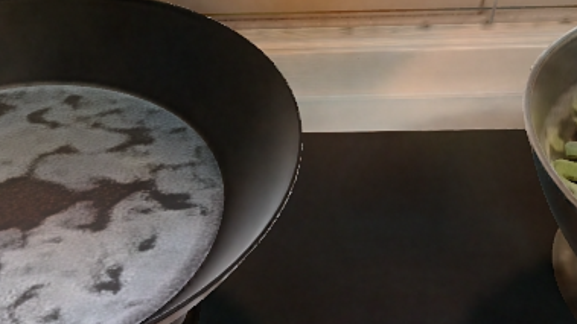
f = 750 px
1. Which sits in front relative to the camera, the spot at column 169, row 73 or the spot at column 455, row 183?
the spot at column 169, row 73
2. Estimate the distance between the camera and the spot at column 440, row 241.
about 54.6 centimetres
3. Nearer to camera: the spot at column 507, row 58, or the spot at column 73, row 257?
the spot at column 73, row 257
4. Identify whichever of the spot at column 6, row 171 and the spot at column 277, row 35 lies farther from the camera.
the spot at column 277, row 35
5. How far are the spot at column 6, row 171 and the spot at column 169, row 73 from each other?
about 13.0 centimetres
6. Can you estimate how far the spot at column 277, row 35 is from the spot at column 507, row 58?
about 20.7 centimetres
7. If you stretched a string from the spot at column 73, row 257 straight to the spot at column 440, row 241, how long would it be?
about 27.0 centimetres
